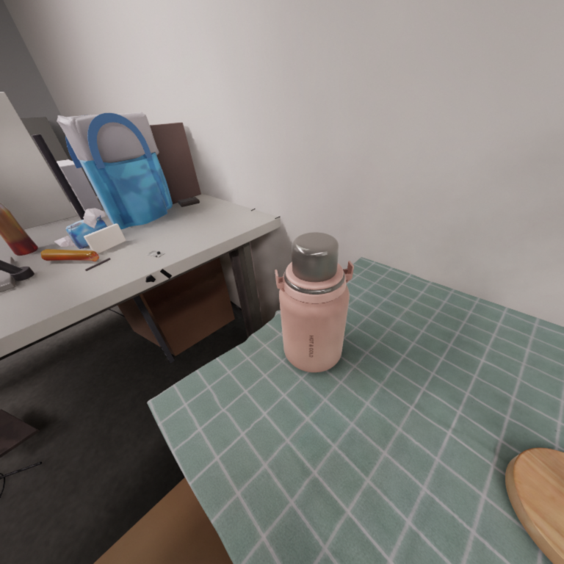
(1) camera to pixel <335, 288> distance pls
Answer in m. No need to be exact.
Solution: About 0.31 meters
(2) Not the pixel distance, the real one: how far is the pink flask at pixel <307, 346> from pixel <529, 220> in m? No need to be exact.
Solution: About 0.44 meters
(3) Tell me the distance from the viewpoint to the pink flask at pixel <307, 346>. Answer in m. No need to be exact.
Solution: About 0.35 meters
